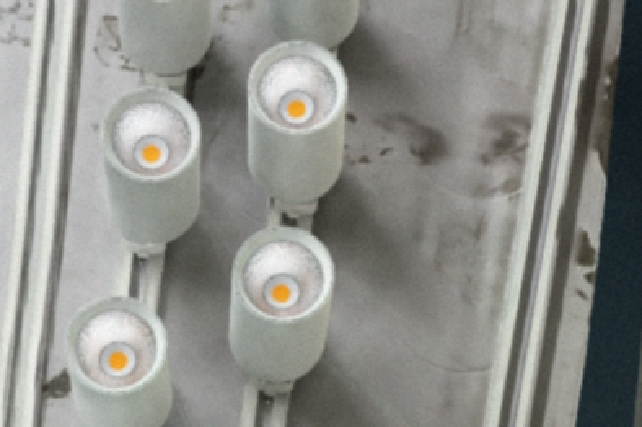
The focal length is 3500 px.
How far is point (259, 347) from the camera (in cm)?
266.4
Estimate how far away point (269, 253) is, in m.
2.629
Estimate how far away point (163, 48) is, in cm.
278.8
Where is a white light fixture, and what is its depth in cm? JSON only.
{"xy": [136, 398], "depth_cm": 259.6}
